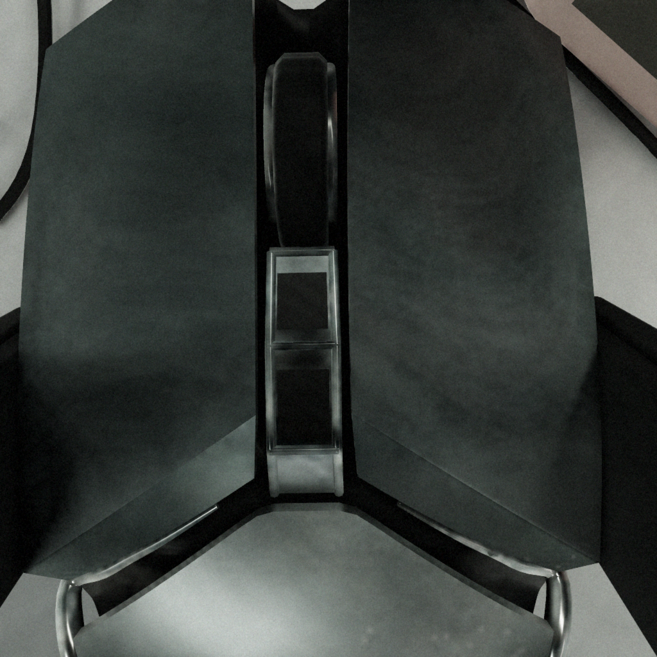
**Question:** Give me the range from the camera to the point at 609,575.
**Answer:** Approximately 5.7 cm

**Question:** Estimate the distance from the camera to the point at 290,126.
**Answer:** Approximately 5.2 cm

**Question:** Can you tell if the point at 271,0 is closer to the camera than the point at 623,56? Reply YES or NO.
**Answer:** YES

